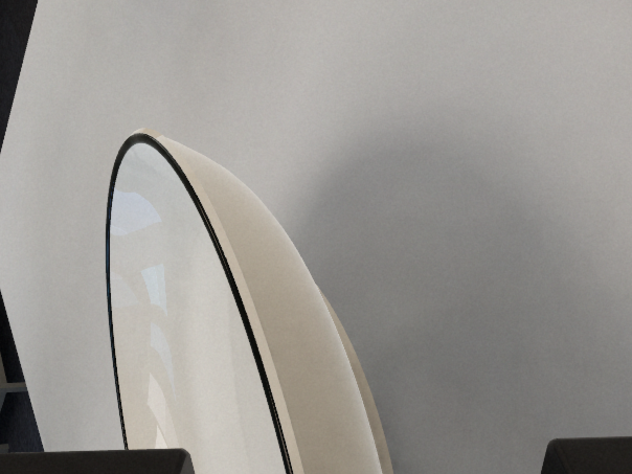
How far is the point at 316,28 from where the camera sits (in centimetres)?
27.9

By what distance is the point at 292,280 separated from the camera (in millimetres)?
123

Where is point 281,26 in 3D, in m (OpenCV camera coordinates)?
(-0.015, -0.092, 0.300)

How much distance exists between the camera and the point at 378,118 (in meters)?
0.245

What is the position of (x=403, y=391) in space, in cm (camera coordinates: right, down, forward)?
(2.9, 5.1, 22.4)

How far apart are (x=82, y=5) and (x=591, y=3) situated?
0.436 m

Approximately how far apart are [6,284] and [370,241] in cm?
48.1

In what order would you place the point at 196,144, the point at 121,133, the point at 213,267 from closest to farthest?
1. the point at 213,267
2. the point at 196,144
3. the point at 121,133

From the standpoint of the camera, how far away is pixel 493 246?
0.200 metres

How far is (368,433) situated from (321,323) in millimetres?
21

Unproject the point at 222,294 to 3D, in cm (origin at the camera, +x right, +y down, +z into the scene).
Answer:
(-2.7, 1.7, 20.0)

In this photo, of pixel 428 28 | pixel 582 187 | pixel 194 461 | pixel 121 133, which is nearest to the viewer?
pixel 582 187

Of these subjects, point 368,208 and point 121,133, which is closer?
point 368,208

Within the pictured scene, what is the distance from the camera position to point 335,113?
0.868 ft

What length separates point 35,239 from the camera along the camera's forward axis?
0.563 metres

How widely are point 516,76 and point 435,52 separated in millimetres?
35

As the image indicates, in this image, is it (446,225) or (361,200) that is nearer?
(446,225)

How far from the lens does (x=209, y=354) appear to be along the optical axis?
0.726ft

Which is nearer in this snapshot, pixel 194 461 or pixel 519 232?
pixel 519 232

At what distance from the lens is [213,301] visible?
209 millimetres

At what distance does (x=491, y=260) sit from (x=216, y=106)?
7.38 inches

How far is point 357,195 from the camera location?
9.86 inches
